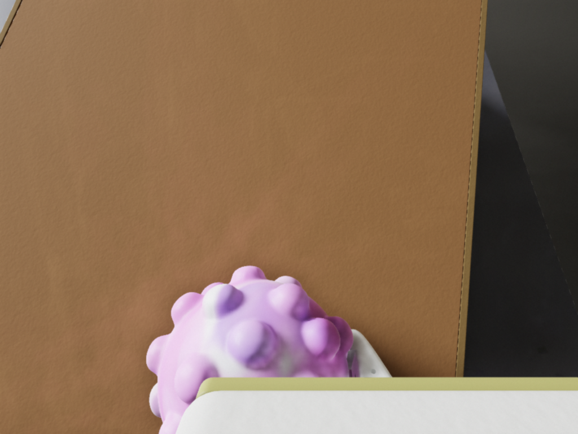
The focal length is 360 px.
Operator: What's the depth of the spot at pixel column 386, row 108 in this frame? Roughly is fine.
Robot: That's 17 cm.
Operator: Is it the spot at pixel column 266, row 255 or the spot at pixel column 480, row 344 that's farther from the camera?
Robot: The spot at pixel column 480, row 344 is farther.
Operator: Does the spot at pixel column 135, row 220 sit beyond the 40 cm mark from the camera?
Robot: Nope.
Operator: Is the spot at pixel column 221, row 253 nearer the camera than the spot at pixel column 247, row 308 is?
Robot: Nope.
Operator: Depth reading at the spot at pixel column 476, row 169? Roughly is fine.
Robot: About 16 cm.
